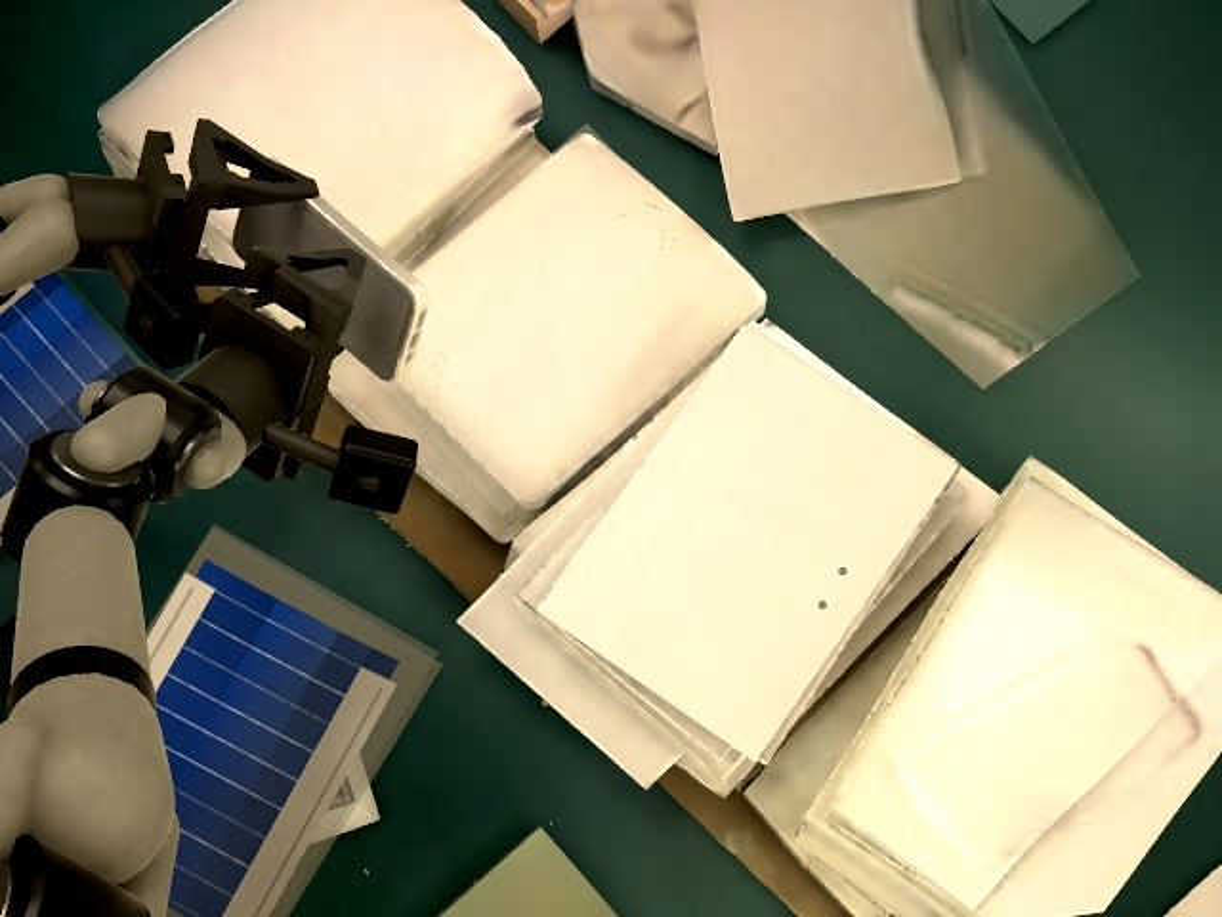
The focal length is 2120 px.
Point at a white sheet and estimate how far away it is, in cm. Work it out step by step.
Position in the image: (716, 554)
Endpoints: (646, 685), (847, 394)
Apparent size = √((847 - 646)² + (685 - 394)²) = 354 px
True size ≈ 23.7 cm
Distance from the camera = focal length · true size / apparent size = 2120 · 23.7 / 354 = 141.9 cm
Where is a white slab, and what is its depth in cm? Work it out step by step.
Position in the image: (510, 256)
Endpoints: (420, 423), (670, 209)
Apparent size = √((670 - 420)² + (423 - 209)²) = 329 px
True size ≈ 23.5 cm
Distance from the camera = focal length · true size / apparent size = 2120 · 23.5 / 329 = 151.4 cm
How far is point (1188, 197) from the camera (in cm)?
159.1
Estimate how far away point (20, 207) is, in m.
1.25
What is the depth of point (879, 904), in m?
1.41
